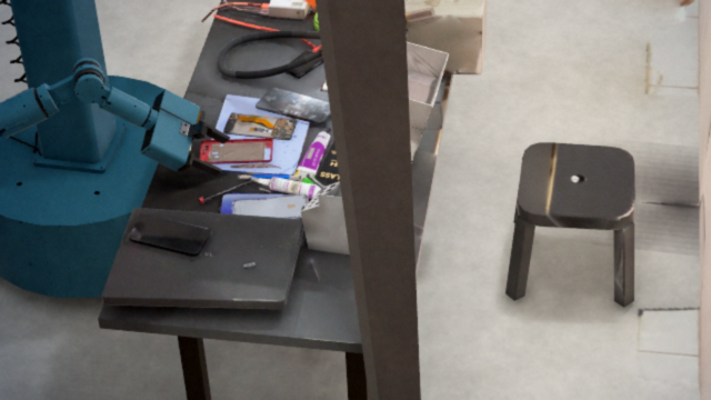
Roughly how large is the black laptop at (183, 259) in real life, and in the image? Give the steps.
Real span ≈ 34.4 cm
Edges: (115, 255), (294, 268)
Apparent span = √((294 - 115)² + (268 - 255)²) = 179 px
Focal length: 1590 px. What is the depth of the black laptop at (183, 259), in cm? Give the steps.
Distance = focal length × real span / apparent span = 1590 × 34.4 / 179 = 305.6 cm
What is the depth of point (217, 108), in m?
3.437
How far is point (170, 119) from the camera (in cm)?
315.7
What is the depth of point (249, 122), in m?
3.380
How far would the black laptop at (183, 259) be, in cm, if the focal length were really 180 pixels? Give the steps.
Distance = focal length × real span / apparent span = 180 × 34.4 / 179 = 34.6 cm
